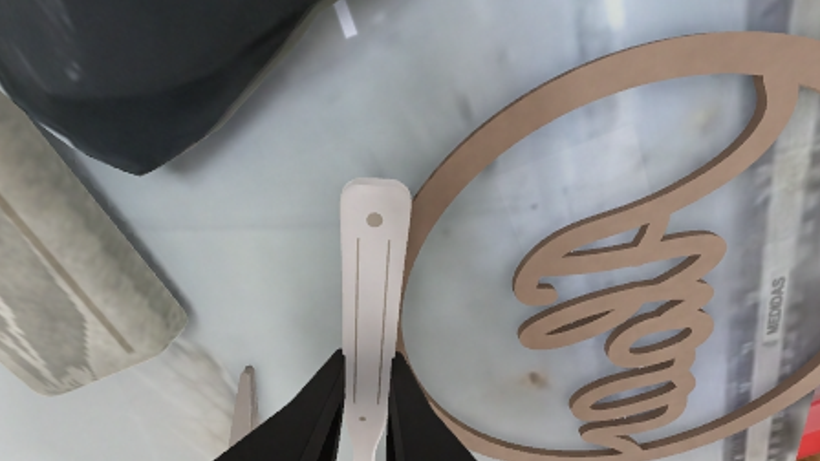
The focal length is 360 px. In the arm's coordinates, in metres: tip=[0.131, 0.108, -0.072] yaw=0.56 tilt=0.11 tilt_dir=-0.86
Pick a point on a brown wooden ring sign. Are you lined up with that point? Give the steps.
Brown wooden ring sign: at (778, 66)
Where the gripper would land: (373, 312)
Gap right in the image ≈ 0.100 m
Gap up in the image ≈ 0.091 m
Image right, in the arm's axes = (cos(yaw), sin(yaw)) = (cos(0.56), sin(0.56)) = (0.847, 0.531)
Image up, in the arm's axes = (-sin(yaw), cos(yaw)) = (-0.531, 0.847)
Move = gap right * image right + gap up * image up = 0.100 * (0.847, 0.531) + 0.091 * (-0.531, 0.847) = (0.036, 0.130) m
New position = tip + move = (0.131, 0.108) + (0.036, 0.130) = (0.167, 0.238) m
Distance to move = sqrt(0.036^2 + 0.130^2) = 0.135 m
Lined up (within 0.02 m)? 0.135 >= 0.02, so no
